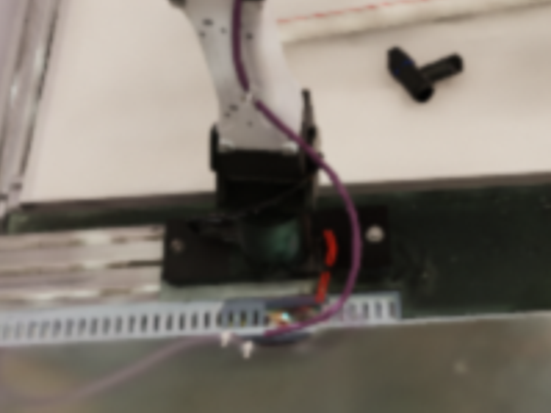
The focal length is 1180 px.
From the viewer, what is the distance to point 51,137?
1194 millimetres

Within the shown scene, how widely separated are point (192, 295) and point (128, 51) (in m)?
0.343

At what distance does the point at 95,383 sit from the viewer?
98.6cm

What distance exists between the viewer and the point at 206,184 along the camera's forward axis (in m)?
1.129

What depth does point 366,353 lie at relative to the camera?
0.978 m

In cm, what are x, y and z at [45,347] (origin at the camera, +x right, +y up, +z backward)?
(-19.8, -12.2, -101.6)

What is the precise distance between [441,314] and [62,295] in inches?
13.38

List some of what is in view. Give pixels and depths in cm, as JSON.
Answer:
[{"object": "black t-shaped fitting", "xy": [419, 92], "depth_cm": 115.4}]

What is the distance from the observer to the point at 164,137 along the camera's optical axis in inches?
46.35

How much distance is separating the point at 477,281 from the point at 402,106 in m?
0.228

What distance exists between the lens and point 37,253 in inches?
42.99

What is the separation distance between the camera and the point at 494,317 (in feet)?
3.269

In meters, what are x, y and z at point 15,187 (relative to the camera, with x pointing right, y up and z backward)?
(-0.260, 0.019, -1.187)

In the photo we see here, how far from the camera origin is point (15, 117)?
127.9 cm

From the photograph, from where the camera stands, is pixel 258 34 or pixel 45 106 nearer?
pixel 258 34

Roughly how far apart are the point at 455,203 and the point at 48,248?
38.0 cm
